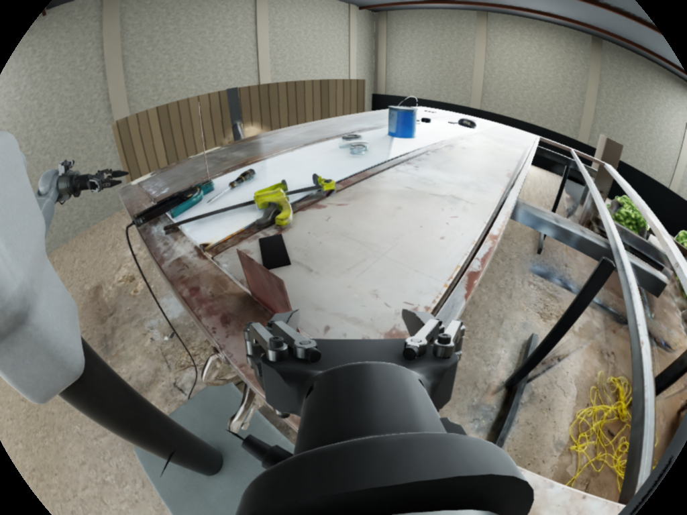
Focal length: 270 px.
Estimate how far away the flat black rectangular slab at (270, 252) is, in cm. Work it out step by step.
Actual size ≈ 5.2 cm
Edge pixels: (261, 254), (286, 249)
Apparent size = √((286 − 261)² + (254 − 249)²) = 25 px
Depth = focal length × actual size ÷ apparent size = 270 × 5.2 ÷ 25 = 56.2 cm
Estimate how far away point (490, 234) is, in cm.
57.9
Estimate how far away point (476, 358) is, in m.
1.333
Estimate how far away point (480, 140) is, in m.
1.511
